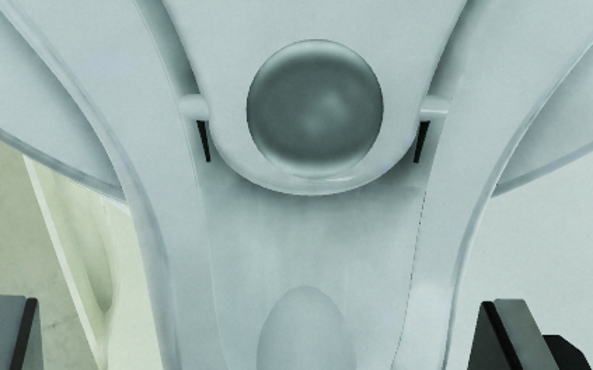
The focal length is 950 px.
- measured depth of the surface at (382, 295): 4.5 inches.
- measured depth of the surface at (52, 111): 4.6 inches.
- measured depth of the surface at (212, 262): 4.3 inches.
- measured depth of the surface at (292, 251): 4.7 inches.
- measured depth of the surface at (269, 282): 4.6 inches.
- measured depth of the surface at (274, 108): 4.2 inches.
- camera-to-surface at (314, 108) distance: 4.2 inches.
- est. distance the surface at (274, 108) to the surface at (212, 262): 0.7 inches.
